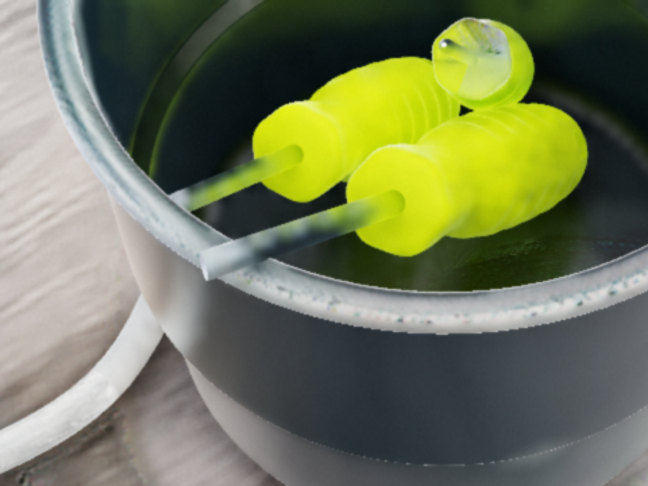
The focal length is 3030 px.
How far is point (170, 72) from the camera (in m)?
0.704
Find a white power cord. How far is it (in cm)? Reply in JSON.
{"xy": [97, 381], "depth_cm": 71.0}
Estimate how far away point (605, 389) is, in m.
0.632
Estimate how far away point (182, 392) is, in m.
0.719
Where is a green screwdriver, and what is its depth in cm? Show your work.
Location: (488, 164)
Edges: (375, 150), (410, 256)
Size in pixels = sqrt((410 - 375)^2 + (256 - 150)^2) = 112 px
Real size: about 2.4 cm
Distance = focal length * real size / size in pixels = 3030 * 2.4 / 112 = 64.9 cm
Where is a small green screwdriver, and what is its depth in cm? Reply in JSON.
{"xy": [488, 69], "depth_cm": 66.7}
